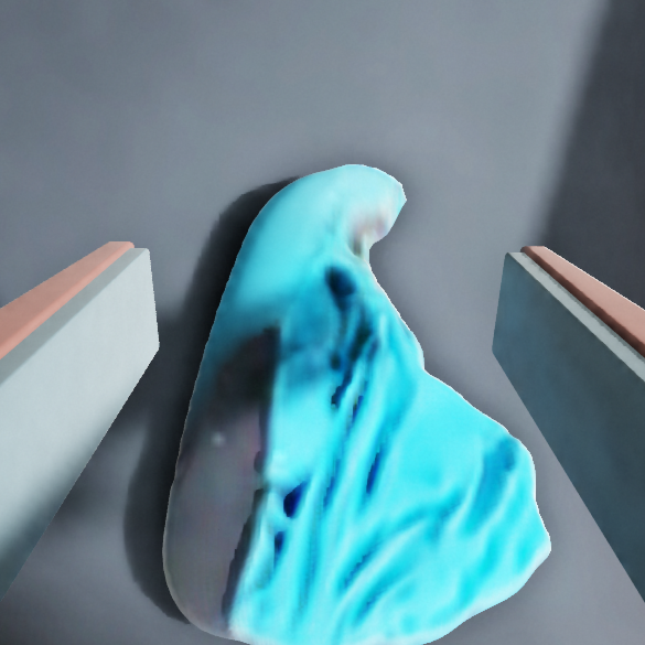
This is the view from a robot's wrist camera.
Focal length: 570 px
Input: How far off is the blue rag @ [279, 476] from whoever took this picture? Use a full sentence.
Output: Relative to the camera, the blue rag @ [279, 476] sits at a depth of 12.9 centimetres.
Input: what's the real distance the spot at pixel [400, 586] to the blue rag @ [279, 476]
Use a full sentence.
Output: A string stretched from the spot at pixel [400, 586] to the blue rag @ [279, 476] would measure 3.6 centimetres.
Input: The spot at pixel [609, 1]: more than 30 centimetres from the lens or not?
Output: no
Input: What's the as-the-crow-flies distance from the spot at pixel [330, 150] to the spot at pixel [609, 1]? Use a full sentence.
Output: The estimated distance from the spot at pixel [609, 1] to the spot at pixel [330, 150] is 7.9 centimetres.
Input: Depth estimate for the spot at pixel [261, 530], please. Use a full sentence.
Output: The spot at pixel [261, 530] sits 12.8 centimetres from the camera.
